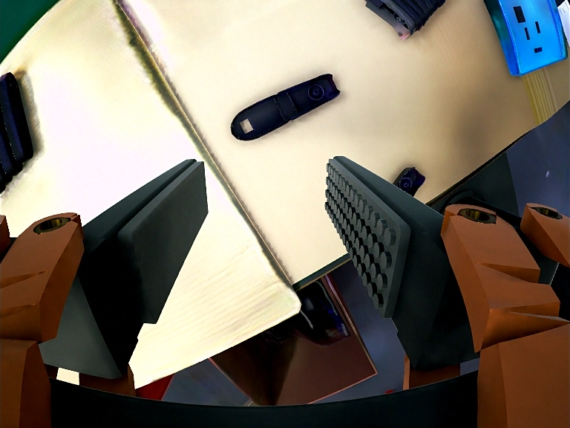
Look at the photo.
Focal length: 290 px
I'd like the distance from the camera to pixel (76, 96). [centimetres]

22.0cm

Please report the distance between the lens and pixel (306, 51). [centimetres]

24.2cm

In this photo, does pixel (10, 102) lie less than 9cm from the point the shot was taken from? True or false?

false

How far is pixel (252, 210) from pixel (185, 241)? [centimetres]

20.2cm

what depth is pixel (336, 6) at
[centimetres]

23.1cm

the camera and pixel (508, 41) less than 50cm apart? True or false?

true

